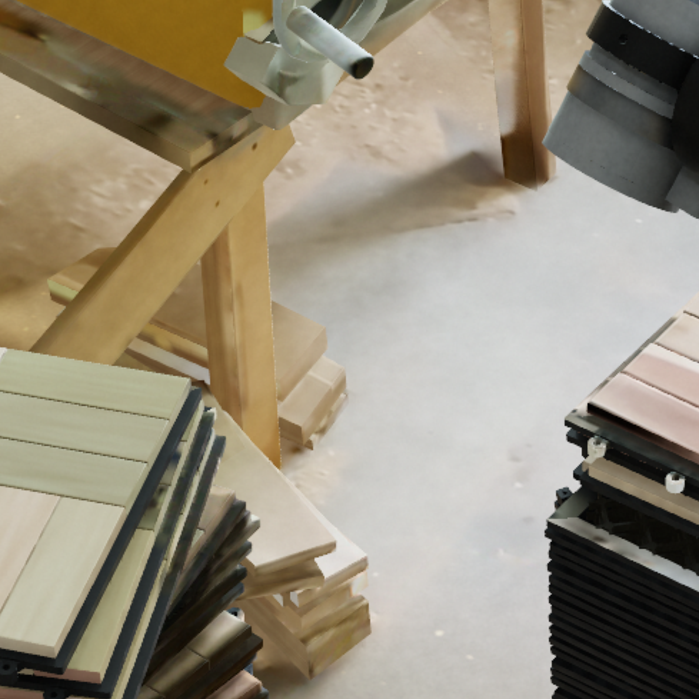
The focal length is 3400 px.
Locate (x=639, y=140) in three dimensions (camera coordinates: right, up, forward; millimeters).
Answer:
(179, 129, 2098)

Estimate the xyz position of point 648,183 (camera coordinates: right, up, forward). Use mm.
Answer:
(185, 103, 2107)

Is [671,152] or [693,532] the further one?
[693,532]

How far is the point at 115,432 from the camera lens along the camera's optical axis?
7.943 ft

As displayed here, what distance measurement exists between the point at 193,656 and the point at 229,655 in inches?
1.21

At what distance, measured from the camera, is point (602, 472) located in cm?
270.9

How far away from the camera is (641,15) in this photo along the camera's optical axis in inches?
82.36

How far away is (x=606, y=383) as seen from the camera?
2.73m

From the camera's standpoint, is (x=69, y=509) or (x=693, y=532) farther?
(x=693, y=532)

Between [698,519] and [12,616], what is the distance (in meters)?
0.63

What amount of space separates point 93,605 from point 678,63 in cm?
55.8

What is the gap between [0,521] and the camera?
2.35m

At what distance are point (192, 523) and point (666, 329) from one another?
1.734ft

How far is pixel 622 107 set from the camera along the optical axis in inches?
82.51

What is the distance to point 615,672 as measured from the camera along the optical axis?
2795 mm

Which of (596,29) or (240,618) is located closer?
(596,29)

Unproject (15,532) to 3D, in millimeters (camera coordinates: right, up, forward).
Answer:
(-230, -126, 2345)

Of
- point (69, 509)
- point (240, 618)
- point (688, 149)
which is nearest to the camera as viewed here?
point (688, 149)

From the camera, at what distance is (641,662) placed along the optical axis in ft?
9.08

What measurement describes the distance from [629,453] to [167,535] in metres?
0.45

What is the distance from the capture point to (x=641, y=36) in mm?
2085

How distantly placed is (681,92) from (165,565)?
0.56 metres

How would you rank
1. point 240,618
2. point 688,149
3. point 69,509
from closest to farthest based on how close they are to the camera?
1. point 688,149
2. point 69,509
3. point 240,618
